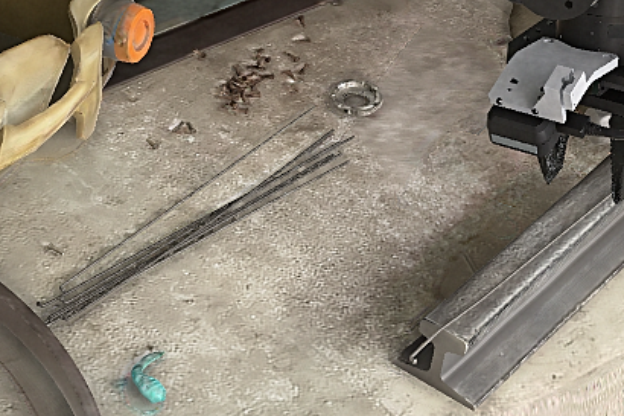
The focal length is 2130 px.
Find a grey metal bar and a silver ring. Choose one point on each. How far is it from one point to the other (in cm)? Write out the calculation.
Grey metal bar: at (589, 255), depth ≈ 145.5 cm
Silver ring: at (373, 96), depth ≈ 158.3 cm
Offset across the image ≈ 18.4 cm
Depth offset = 158.3 - 145.5 = 12.8 cm
Distance = √(offset across the image² + depth offset²) = √(18.4² + 12.8²) = 22.4 cm
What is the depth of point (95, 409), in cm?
129.5
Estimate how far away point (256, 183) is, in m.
1.504
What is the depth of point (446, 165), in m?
1.535
